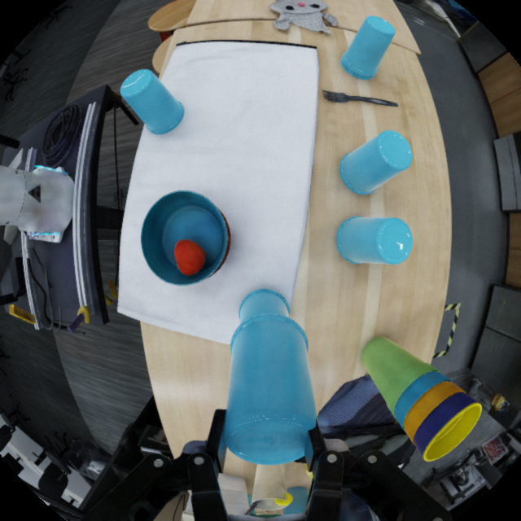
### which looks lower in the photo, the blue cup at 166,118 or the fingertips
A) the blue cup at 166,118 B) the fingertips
B

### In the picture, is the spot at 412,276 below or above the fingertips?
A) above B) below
A

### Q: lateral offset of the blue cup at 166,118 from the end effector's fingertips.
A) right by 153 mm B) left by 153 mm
B

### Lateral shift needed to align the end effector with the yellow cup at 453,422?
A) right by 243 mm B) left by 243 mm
A

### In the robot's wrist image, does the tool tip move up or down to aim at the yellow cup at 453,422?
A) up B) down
B

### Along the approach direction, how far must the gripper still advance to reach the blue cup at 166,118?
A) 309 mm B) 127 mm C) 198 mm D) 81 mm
C

